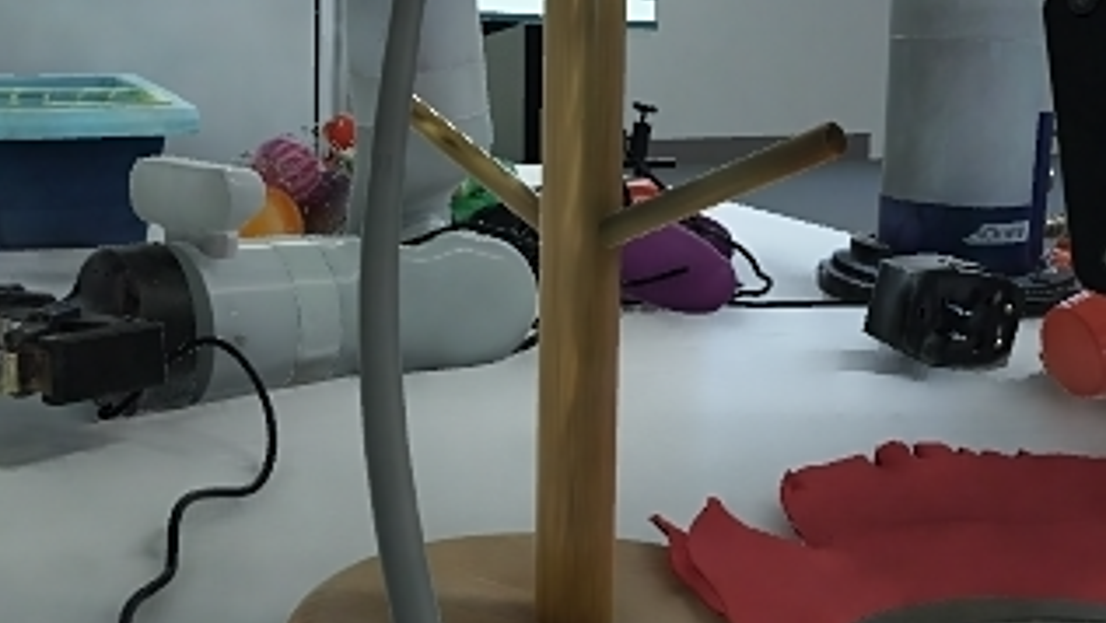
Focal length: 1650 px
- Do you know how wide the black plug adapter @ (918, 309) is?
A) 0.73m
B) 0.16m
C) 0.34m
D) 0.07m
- D) 0.07m
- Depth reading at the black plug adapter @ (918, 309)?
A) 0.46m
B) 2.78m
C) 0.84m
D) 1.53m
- C) 0.84m
